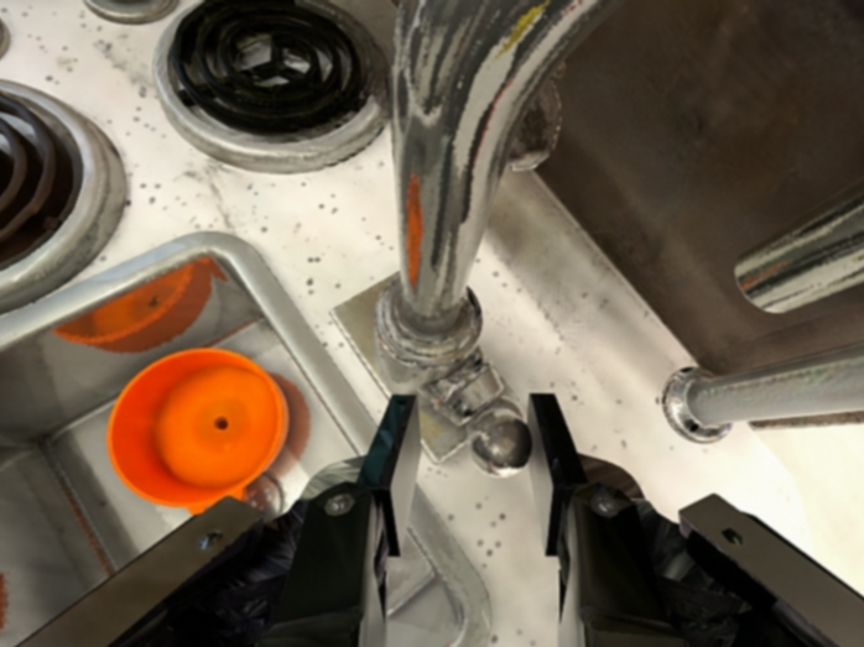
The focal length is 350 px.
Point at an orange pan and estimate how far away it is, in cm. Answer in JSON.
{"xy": [185, 444], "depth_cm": 22.0}
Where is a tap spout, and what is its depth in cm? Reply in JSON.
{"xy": [479, 111], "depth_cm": 4.0}
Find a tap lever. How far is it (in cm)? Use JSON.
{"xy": [489, 429], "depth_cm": 8.8}
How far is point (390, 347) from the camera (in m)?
0.119
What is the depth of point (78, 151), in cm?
18.4
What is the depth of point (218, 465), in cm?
22.0
